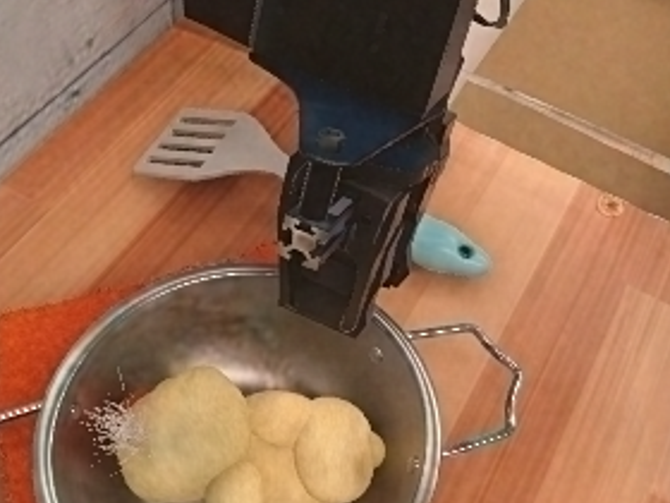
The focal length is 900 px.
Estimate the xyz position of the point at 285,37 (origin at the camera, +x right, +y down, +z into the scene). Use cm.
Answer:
(-1.1, -5.0, 21.1)

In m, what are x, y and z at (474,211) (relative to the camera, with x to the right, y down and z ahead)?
(0.049, -0.014, 0.312)

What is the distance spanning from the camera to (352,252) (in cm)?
21.6

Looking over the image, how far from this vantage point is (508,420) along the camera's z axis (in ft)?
0.75

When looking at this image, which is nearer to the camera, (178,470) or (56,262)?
(178,470)

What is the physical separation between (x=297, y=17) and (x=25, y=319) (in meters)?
0.12

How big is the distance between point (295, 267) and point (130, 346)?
0.165 feet

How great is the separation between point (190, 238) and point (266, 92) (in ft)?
0.23

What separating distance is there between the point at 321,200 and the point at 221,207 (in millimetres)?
121

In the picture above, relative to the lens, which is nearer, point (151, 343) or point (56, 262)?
point (151, 343)

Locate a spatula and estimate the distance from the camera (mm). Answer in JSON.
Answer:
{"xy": [242, 147], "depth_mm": 299}

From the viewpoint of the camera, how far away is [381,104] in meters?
0.21

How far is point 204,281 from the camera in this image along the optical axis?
247 mm

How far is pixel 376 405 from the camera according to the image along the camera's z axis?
24.9cm

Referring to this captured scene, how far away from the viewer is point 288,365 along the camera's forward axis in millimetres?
261

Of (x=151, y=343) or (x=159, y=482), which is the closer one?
(x=159, y=482)

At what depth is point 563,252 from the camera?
304 mm

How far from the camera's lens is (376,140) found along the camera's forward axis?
0.20 meters
